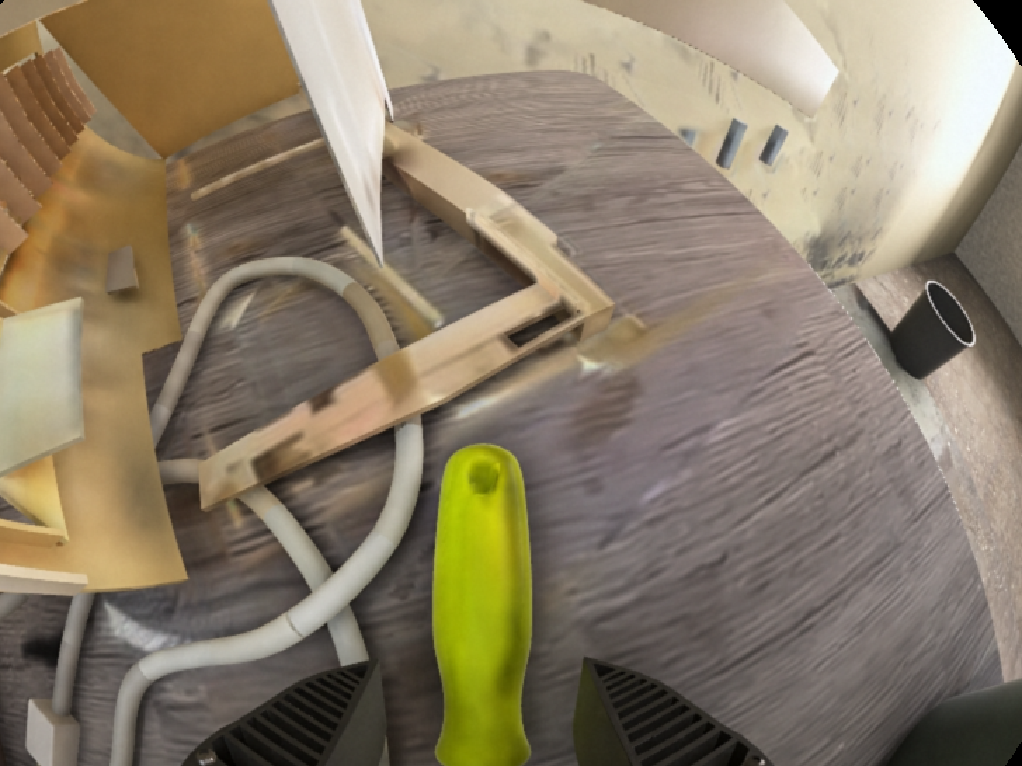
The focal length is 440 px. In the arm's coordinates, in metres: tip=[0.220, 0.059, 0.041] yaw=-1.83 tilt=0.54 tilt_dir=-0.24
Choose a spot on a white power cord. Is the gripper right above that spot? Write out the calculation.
White power cord: at (379, 545)
Going straight down, the gripper lands at: (482, 686)
Gap right in the picture ≈ -0.029 m
Gap up in the picture ≈ 0.040 m
Picture right, in the arm's axes = (cos(yaw), sin(yaw)) = (cos(-1.83), sin(-1.83)) = (-0.256, -0.967)
Picture up, in the arm's axes = (-sin(yaw), cos(yaw)) = (0.967, -0.256)
Move = gap right × picture right + gap up × picture up = -0.029 × (-0.256, -0.967) + 0.040 × (0.967, -0.256) = (0.046, 0.018) m
New position = tip + move = (0.220, 0.059) + (0.046, 0.018) = (0.266, 0.077) m
Length of the move = √(0.046² + 0.018²) = 0.049 m
Lined up (within 0.02 m)? 0.049 ≥ 0.02, so no
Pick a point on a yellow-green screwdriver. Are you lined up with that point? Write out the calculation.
Yellow-green screwdriver: at (472, 553)
Going straight down, the gripper lands at: (482, 686)
Gap right in the picture ≈ -0.002 m
Gap up in the picture ≈ 0.037 m
Picture right, in the arm's axes = (cos(yaw), sin(yaw)) = (cos(-1.83), sin(-1.83)) = (-0.256, -0.967)
Picture up, in the arm's axes = (-sin(yaw), cos(yaw)) = (0.967, -0.256)
Move = gap right × picture right + gap up × picture up = -0.002 × (-0.256, -0.967) + 0.037 × (0.967, -0.256) = (0.036, -0.008) m
New position = tip + move = (0.220, 0.059) + (0.036, -0.008) = (0.256, 0.051) m
Length of the move = √(0.036² + (-0.008)²) = 0.037 m
Lined up (within 0.02 m)? 0.037 ≥ 0.02, so no
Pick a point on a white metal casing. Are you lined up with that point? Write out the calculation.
White metal casing: at (333, 84)
Going straight down, the gripper lands at: (482, 686)
Gap right in the picture ≈ -0.052 m
Gap up in the picture ≈ 0.174 m
Picture right, in the arm's axes = (cos(yaw), sin(yaw)) = (cos(-1.83), sin(-1.83)) = (-0.256, -0.967)
Picture up, in the arm's axes = (-sin(yaw), cos(yaw)) = (0.967, -0.256)
Move = gap right × picture right + gap up × picture up = -0.052 × (-0.256, -0.967) + 0.174 × (0.967, -0.256) = (0.182, 0.006) m
New position = tip + move = (0.220, 0.059) + (0.182, 0.006) = (0.402, 0.065) m
Length of the move = √(0.182² + 0.006²) = 0.182 m
Lined up (within 0.02 m)? 0.182 ≥ 0.02, so no
